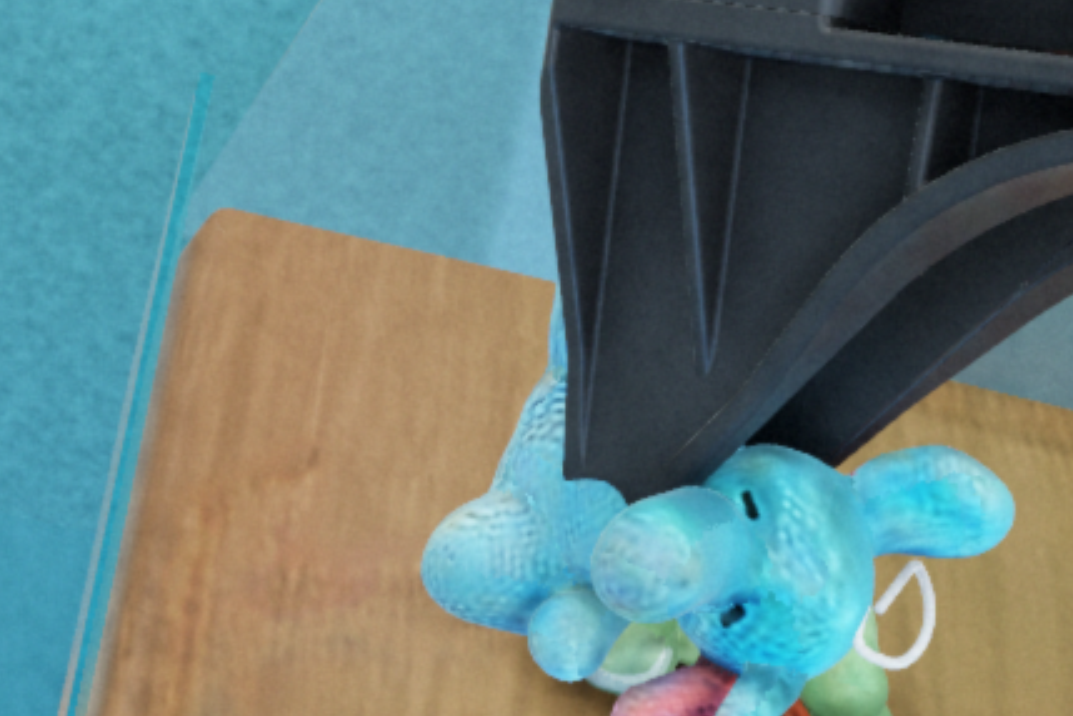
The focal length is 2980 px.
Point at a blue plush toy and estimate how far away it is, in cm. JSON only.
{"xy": [794, 612], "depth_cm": 43.3}
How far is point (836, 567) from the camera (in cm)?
43.5
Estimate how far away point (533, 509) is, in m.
0.45
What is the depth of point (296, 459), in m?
0.60
